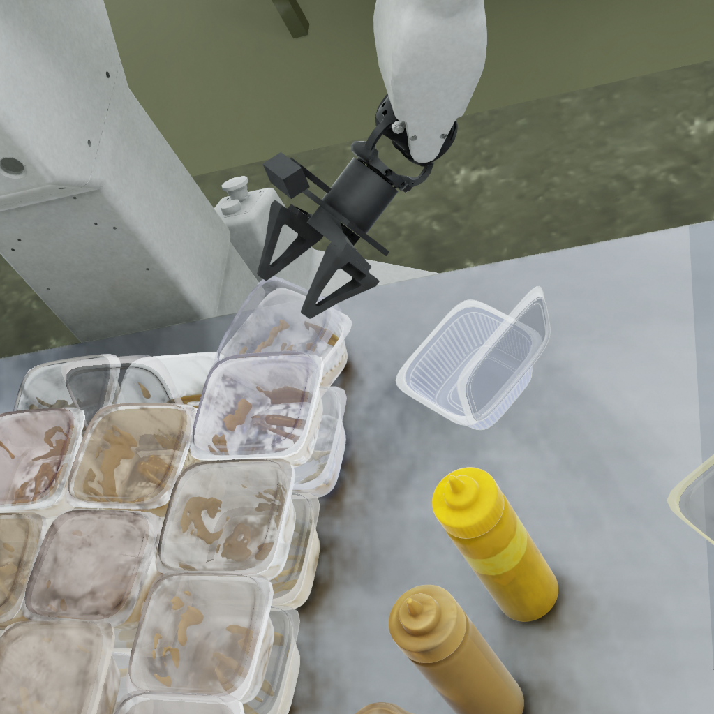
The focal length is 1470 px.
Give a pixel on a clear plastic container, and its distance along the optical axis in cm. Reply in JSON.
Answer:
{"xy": [500, 364], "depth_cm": 133.0}

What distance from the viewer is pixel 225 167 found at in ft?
10.480

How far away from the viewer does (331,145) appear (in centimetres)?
309.9

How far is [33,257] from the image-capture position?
1.701m

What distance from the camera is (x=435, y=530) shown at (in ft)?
4.573

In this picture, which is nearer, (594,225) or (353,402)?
(353,402)

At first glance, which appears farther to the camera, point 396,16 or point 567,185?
point 567,185

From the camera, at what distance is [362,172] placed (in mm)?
1456

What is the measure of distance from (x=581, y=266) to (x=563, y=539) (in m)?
0.316

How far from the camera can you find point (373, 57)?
321.2 centimetres

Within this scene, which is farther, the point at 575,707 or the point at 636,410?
the point at 636,410

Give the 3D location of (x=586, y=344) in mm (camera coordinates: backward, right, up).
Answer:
(-1450, 227, 12)

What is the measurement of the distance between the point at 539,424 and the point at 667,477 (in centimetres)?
14.4

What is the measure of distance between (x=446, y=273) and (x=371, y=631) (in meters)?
0.415

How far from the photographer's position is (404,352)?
1.536 m

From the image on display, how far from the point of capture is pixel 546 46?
3017 millimetres

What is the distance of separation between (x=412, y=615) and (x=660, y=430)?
1.186 feet

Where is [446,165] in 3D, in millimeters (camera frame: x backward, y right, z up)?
(-2932, 178, 383)
